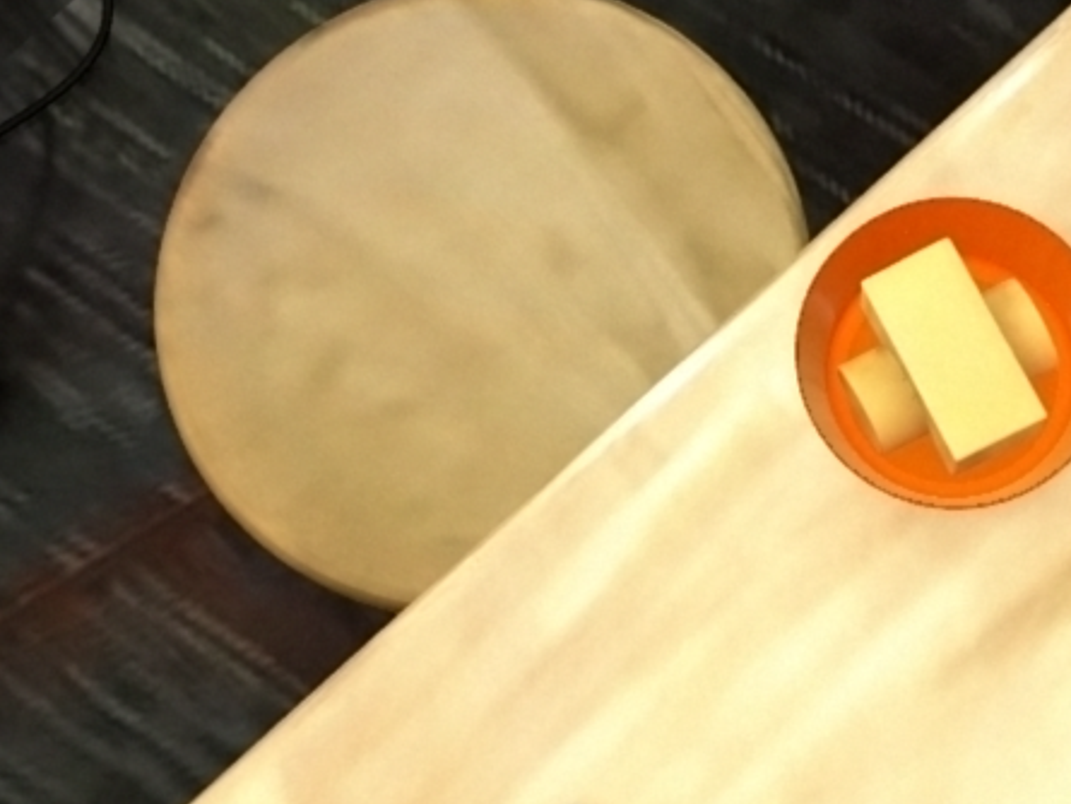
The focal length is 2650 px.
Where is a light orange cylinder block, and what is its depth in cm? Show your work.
Position in the image: (877, 400)
Edges: (860, 356), (904, 445)
Size in pixels = √((904 - 860)² + (445 - 356)²) = 99 px
Actual size ≈ 3.8 cm
Distance = focal length · actual size / size in pixels = 2650 · 3.8 / 99 = 101.7 cm
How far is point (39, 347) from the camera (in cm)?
205.2
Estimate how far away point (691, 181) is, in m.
1.371
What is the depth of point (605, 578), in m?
1.021
